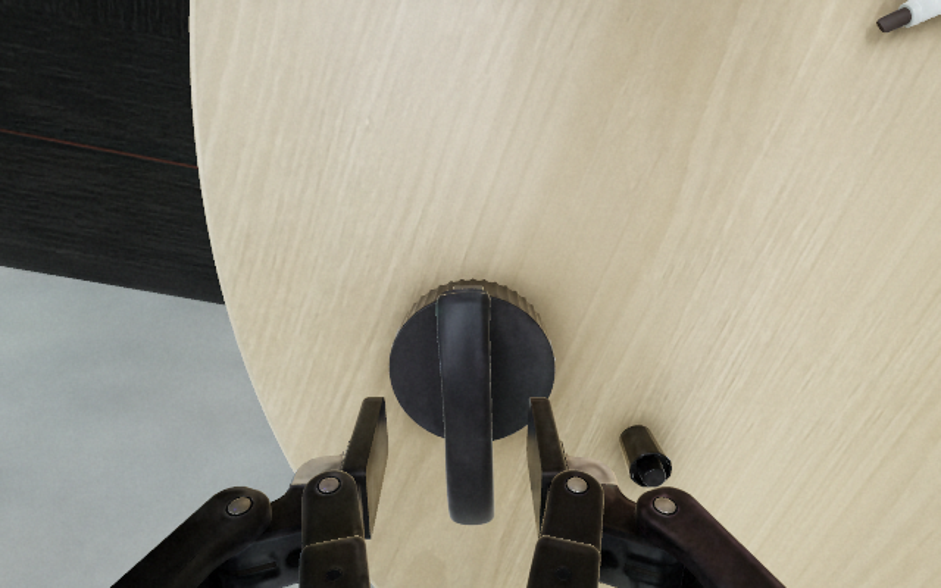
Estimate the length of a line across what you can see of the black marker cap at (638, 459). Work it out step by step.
Physical span ≈ 1.8 cm
Endpoints: (626, 468), (661, 445)
Span in the image = √((661 − 626)² + (468 − 445)²) = 42 px
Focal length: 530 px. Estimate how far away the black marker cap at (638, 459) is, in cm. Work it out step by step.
Depth = focal length × physical span / span in the image = 530 × 1.8 / 42 = 22.7 cm
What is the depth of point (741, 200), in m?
0.210
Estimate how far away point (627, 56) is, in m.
0.194
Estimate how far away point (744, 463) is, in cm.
25.0
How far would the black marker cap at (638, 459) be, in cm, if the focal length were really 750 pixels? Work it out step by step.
Depth = focal length × physical span / span in the image = 750 × 1.8 / 42 = 32.1 cm
